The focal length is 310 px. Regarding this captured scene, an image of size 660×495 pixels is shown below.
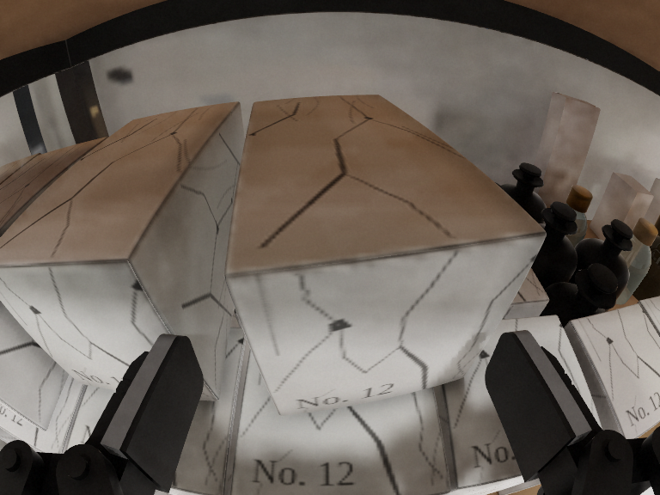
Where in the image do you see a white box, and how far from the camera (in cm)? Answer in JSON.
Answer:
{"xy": [427, 259], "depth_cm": 6.1}

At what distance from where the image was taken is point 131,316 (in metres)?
0.070

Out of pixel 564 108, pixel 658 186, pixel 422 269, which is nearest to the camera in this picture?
pixel 422 269

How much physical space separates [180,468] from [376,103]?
18.9cm

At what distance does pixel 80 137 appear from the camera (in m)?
0.343

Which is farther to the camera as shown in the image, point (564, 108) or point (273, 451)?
point (564, 108)

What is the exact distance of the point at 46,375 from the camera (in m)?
0.090

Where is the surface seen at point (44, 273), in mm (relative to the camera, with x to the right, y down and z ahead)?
(-78, 7, 59)

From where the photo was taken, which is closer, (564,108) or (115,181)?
(115,181)

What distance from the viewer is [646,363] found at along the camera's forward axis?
0.098 meters

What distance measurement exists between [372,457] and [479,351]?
0.053m

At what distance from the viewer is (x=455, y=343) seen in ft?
0.292

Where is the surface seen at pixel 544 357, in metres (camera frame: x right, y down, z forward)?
(0.053, 0.027, 0.061)

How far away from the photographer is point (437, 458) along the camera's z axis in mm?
88

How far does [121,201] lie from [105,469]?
7.3cm

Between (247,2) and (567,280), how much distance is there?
1.559 feet

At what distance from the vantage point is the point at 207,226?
0.371 ft

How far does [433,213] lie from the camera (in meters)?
0.070
